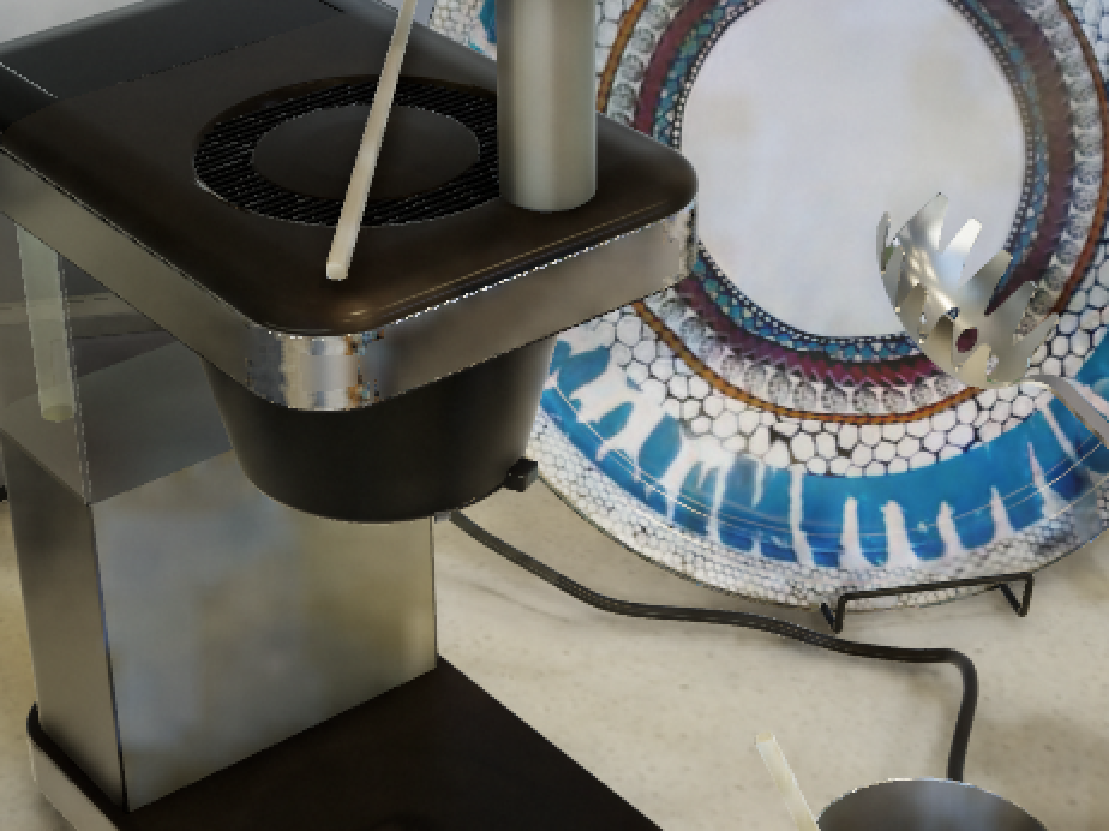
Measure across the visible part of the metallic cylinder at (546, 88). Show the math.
Physical size ≈ 3.1 cm
Opposite edges: (496, 88), (594, 88)
Apparent size = 594 − 496 = 98 px
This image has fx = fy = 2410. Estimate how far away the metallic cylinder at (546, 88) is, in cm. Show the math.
Distance from the camera = focal length × physical size / apparent size = 2410 × 3.1 / 98 = 76.2 cm
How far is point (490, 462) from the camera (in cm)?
83.0
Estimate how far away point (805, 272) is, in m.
1.154
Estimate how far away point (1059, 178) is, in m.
1.171
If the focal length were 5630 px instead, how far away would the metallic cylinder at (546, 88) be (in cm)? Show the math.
Distance from the camera = focal length × physical size / apparent size = 5630 × 3.1 / 98 = 178.1 cm
